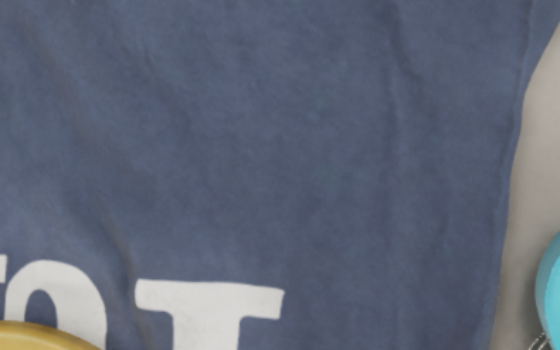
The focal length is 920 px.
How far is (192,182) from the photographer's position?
391mm

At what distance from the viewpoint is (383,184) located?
0.386 m

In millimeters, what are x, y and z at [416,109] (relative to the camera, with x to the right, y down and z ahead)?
(56, -27, 382)

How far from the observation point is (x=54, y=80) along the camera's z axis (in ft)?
1.273

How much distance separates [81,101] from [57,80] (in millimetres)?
15

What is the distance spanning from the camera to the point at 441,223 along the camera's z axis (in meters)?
0.386

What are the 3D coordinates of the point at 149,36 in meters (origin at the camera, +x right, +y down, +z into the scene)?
(-0.055, -0.058, 0.382)

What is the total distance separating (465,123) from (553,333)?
0.091 metres

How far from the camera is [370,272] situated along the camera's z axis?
0.390 meters

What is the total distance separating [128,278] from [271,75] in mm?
108

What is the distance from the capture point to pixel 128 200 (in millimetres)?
391

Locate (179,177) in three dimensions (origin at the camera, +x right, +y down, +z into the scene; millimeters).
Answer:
(-43, 1, 390)

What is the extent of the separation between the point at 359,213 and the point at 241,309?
66 millimetres

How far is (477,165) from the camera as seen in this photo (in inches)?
15.02

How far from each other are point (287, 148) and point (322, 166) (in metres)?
0.017

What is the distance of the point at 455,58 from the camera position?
0.378 m

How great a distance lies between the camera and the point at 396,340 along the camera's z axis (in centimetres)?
39.0

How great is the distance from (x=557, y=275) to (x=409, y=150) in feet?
0.251
